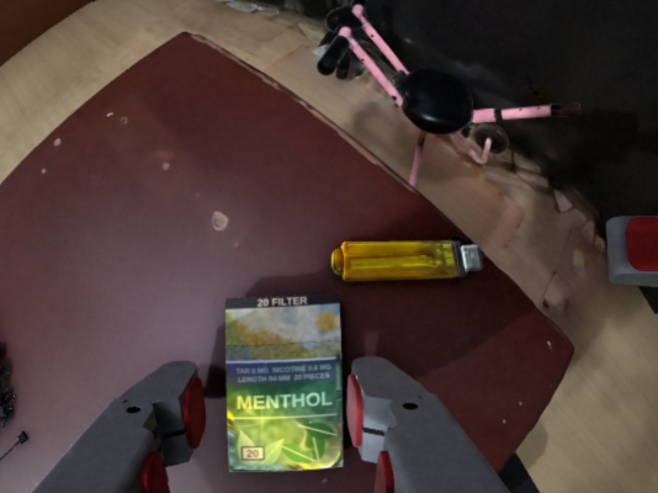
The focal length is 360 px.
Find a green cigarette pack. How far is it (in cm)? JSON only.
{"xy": [266, 406], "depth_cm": 17.2}
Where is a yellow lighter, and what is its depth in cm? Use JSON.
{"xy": [426, 255], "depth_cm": 21.0}
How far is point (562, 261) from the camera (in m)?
1.011
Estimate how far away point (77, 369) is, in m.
0.200
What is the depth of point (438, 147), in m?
1.153
